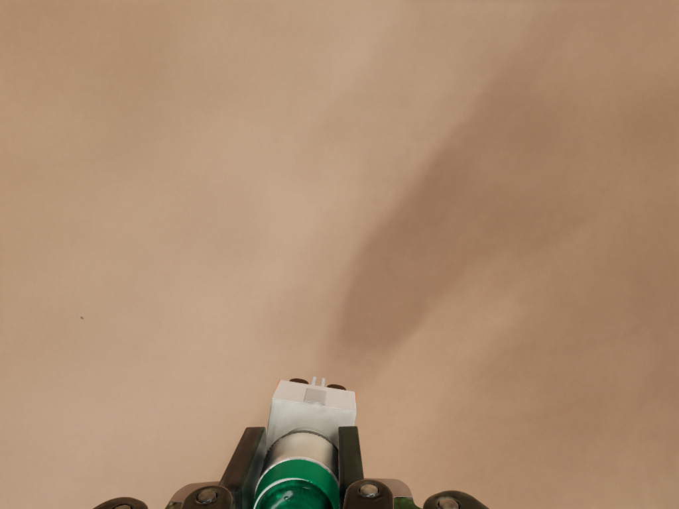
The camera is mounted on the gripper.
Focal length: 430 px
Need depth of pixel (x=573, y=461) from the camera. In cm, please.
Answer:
25.8
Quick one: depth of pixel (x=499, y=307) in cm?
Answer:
24.9
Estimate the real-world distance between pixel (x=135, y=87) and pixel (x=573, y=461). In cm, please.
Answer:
32.9
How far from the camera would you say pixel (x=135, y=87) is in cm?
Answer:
23.2
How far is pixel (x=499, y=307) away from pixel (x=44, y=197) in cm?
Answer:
26.0
